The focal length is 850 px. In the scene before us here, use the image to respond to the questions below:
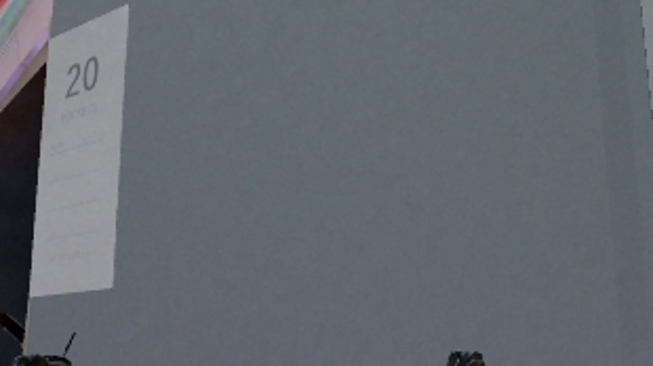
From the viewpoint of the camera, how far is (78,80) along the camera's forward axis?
0.293m

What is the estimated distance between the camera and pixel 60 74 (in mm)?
302

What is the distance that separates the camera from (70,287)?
27.6cm

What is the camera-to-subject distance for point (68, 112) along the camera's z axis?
0.294 meters

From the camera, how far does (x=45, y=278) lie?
11.28 inches

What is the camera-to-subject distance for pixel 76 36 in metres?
0.298

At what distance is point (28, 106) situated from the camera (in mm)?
523

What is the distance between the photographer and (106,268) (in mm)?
264

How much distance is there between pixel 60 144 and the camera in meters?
0.294
